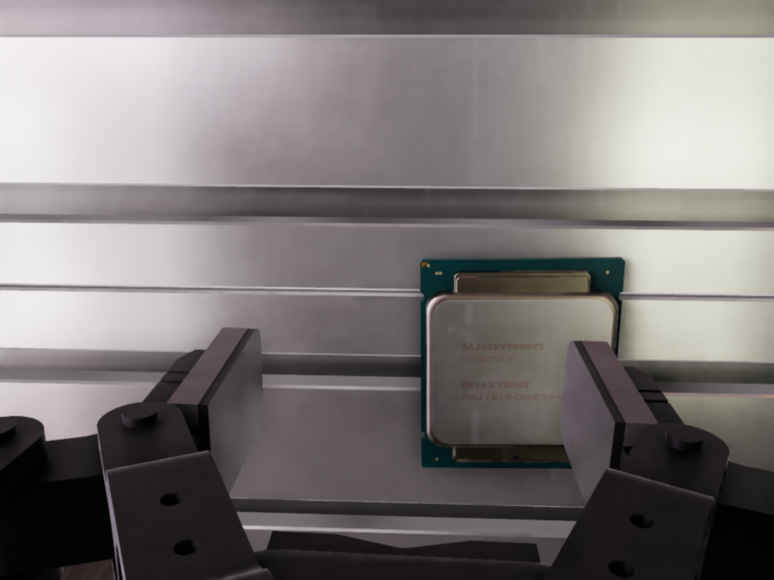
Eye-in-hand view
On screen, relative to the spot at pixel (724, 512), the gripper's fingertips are higher.
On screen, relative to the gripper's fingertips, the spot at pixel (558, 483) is lower.
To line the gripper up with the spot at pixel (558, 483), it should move 4 centimetres to the right and 4 centimetres down.
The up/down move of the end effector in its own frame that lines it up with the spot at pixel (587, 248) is 2 centimetres up.
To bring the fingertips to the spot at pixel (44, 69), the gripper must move 8 centimetres to the left, 6 centimetres up and 2 centimetres forward.
